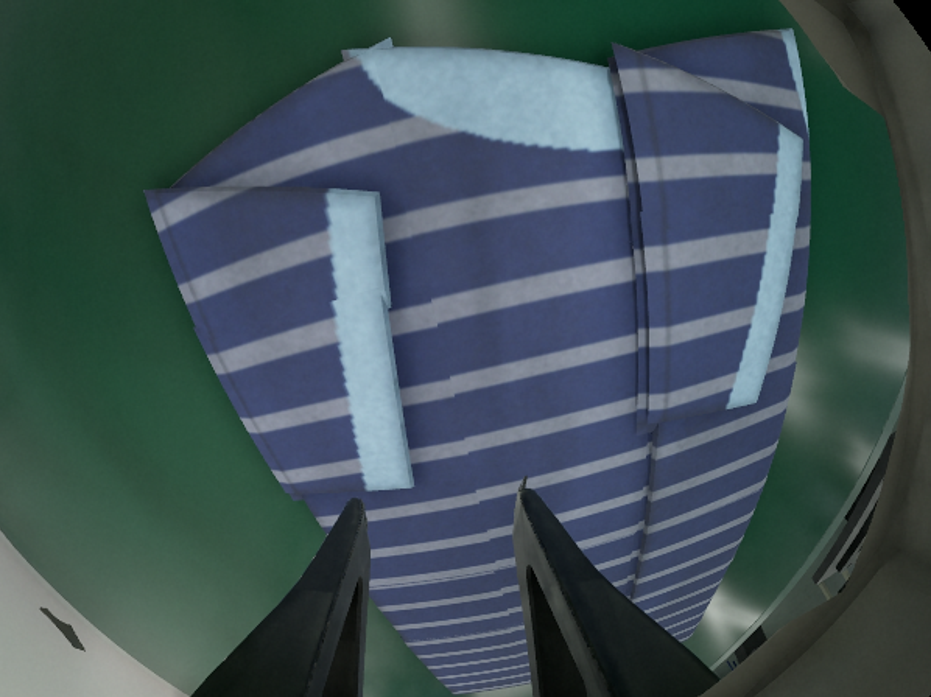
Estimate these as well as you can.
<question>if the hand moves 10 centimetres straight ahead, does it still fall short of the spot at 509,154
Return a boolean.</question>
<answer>false</answer>
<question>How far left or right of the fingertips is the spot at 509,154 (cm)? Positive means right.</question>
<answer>2.0</answer>
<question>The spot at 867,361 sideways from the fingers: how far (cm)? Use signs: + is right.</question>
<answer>24.4</answer>
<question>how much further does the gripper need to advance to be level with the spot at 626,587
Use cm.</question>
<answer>2.7</answer>
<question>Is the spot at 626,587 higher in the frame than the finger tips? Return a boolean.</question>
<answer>false</answer>
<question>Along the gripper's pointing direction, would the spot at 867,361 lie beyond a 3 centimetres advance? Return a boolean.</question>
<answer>true</answer>
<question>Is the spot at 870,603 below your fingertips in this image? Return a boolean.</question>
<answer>true</answer>
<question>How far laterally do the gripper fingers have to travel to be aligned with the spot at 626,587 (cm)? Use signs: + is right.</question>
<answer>11.5</answer>
